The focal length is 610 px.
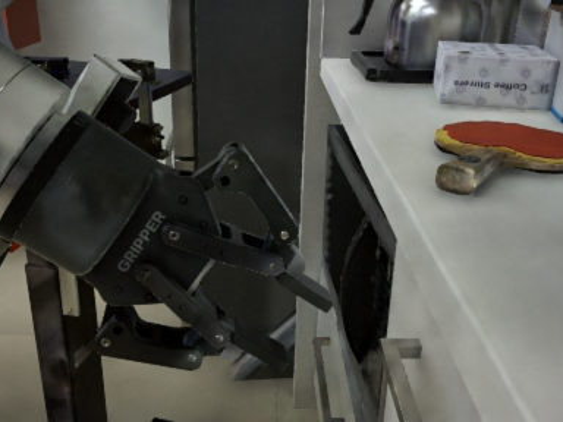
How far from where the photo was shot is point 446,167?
0.49 metres

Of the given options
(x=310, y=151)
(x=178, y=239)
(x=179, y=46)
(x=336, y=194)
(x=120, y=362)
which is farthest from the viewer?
(x=120, y=362)

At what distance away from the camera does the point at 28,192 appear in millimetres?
280

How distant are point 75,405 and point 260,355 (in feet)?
2.08

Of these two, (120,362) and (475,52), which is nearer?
(475,52)

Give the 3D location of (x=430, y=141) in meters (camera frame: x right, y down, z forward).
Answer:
(0.157, -0.073, 0.641)

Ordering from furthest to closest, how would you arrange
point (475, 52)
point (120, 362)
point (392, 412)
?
1. point (120, 362)
2. point (475, 52)
3. point (392, 412)

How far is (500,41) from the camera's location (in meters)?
1.01

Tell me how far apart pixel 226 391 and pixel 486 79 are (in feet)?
3.57

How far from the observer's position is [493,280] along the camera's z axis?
14.17 inches

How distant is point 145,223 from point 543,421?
20.7 cm

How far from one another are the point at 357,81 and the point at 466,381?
2.276ft

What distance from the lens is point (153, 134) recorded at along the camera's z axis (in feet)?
2.69

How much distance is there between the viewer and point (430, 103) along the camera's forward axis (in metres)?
0.82

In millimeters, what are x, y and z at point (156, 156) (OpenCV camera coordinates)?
(-170, -74, 831)

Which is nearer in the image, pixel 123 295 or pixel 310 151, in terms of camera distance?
pixel 123 295

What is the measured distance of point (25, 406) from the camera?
1.51 m

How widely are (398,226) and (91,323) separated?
22.48 inches

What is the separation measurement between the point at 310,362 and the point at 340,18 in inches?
31.31

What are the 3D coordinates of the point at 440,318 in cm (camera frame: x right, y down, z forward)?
(9.8, 6.6, 37.5)

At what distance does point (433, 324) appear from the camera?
458 millimetres

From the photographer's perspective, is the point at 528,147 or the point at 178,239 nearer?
the point at 178,239

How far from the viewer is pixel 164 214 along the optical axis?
1.046 ft
